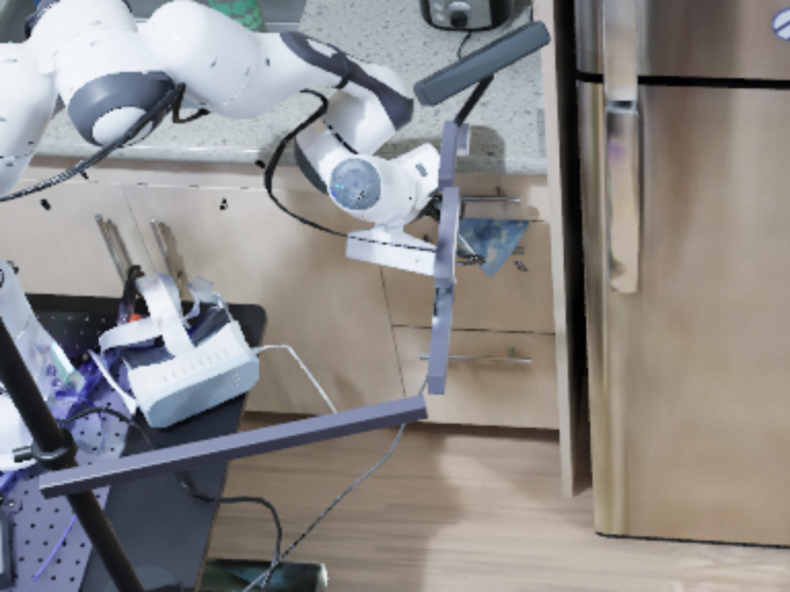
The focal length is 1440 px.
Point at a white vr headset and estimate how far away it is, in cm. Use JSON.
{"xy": [182, 368], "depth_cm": 199.4}
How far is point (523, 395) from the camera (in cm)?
270.8
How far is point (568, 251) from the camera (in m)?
2.37
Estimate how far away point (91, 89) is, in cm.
159.3
